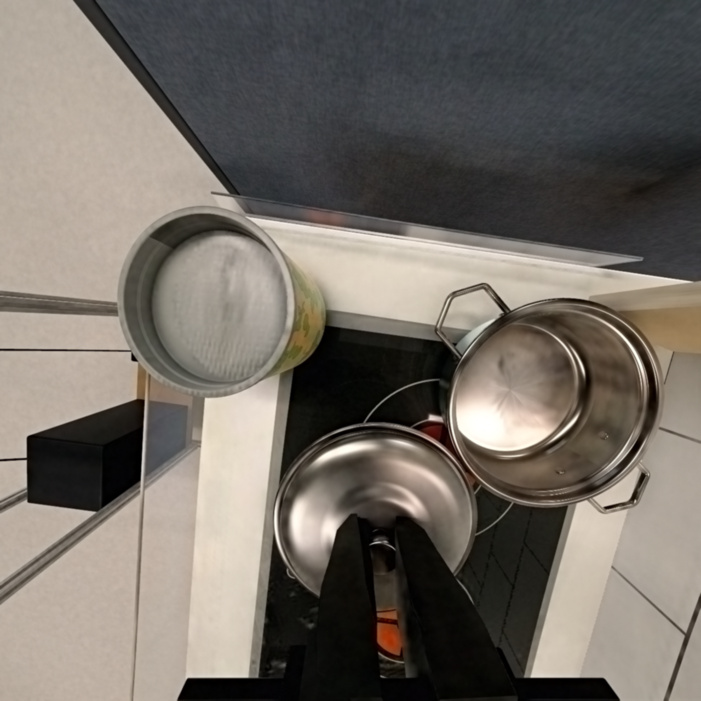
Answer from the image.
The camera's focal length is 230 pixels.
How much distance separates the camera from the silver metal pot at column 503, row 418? Approximately 0.138 meters
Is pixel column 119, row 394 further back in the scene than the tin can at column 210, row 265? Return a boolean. True
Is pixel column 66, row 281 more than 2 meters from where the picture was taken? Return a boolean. False
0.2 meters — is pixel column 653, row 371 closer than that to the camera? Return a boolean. True
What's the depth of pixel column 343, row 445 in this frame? Approximately 0.095 meters
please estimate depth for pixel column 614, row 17 Approximately 0.138 meters
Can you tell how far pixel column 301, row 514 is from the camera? Approximately 0.095 meters
